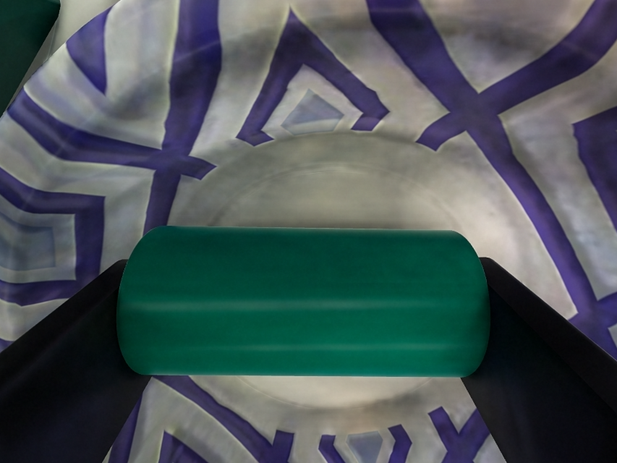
The green cylinder near (349, 306) is how far from the camera (cm)? Return JSON.
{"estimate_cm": 4.9}
Which of point (604, 29) and point (137, 393) is the camera farther from? Return JSON.
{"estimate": "point (137, 393)"}
Camera-to-point (557, 81) range (cm)? Return JSON.
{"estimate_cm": 4.0}
Along the viewing direction, how far away is point (299, 207) (cm)? Return JSON.
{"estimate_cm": 8.1}
Find the depth of point (16, 410). Use cm. Return JSON.
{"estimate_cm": 3.2}
depth of point (328, 363)
Use cm. Return JSON.
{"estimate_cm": 5.1}
From this vantage point, how far off is point (8, 58) (cm)? Return JSON.
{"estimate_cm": 5.5}
